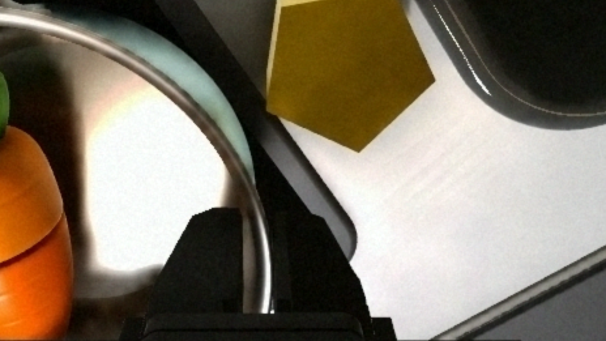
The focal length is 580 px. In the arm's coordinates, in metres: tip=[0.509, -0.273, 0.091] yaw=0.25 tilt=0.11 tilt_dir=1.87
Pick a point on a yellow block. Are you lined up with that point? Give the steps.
Yellow block: at (319, 34)
Spot straight below the gripper: (260, 177)
Error right in the image ~ 0.013 m
Error up in the image ~ 0.052 m
Image right, in the arm's axes = (cos(yaw), sin(yaw)) = (cos(0.25), sin(0.25)) = (0.969, 0.247)
Image up, in the arm's axes = (-sin(yaw), cos(yaw)) = (-0.247, 0.969)
Move = error right * image right + error up * image up = 0.013 * (0.969, 0.247) + 0.052 * (-0.247, 0.969) = (0.000, 0.054) m
Goal = tip + move = (0.509, -0.273) + (0.000, 0.054) = (0.509, -0.219) m
Distance to move = sqrt(0.000**2 + 0.054**2) = 0.054 m
Lined up (within 0.02 m)? 0.054 >= 0.02, so no
